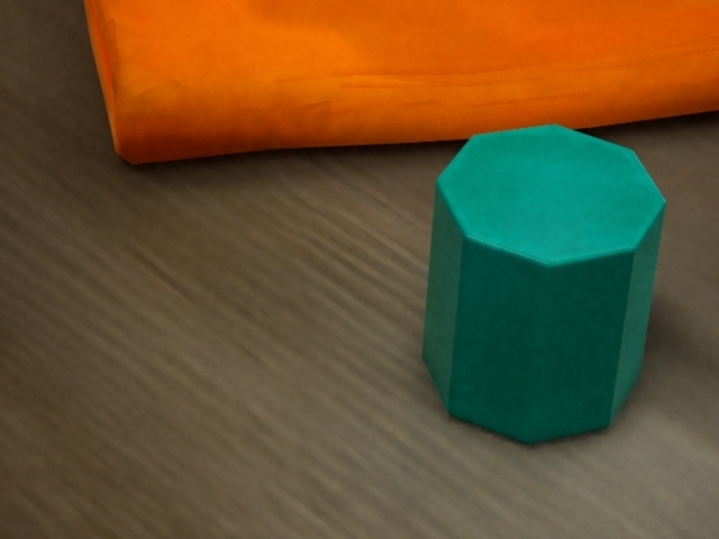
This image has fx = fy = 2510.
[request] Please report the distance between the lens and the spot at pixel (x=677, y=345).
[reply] Approx. 46.2 cm
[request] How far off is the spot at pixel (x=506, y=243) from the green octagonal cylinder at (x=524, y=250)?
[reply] Approx. 0.3 cm
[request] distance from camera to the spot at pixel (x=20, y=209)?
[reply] Approx. 48.6 cm
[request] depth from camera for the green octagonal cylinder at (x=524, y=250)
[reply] Approx. 41.5 cm
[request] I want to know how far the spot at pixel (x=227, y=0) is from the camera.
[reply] Approx. 51.0 cm
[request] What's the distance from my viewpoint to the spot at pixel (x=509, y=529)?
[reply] Approx. 42.3 cm
